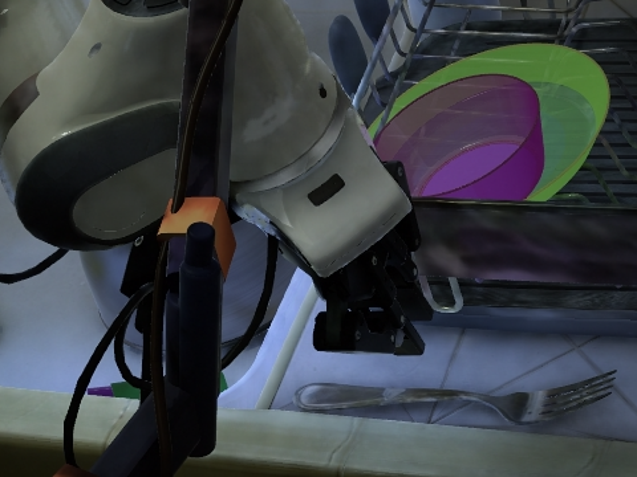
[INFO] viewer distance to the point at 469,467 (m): 1.37
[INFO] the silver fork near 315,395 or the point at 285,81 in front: point at 285,81
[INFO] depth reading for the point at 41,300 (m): 1.87
